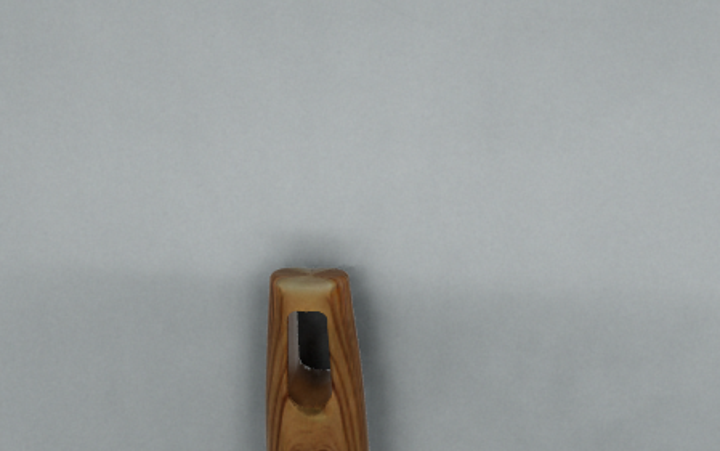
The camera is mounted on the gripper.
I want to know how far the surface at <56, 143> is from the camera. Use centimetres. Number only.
15.2
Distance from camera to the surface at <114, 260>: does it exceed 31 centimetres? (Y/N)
N
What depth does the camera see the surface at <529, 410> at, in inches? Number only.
6.5
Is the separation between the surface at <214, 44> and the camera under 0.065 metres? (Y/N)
N
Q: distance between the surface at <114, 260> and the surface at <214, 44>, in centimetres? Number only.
5.3
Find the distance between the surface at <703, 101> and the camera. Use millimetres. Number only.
133
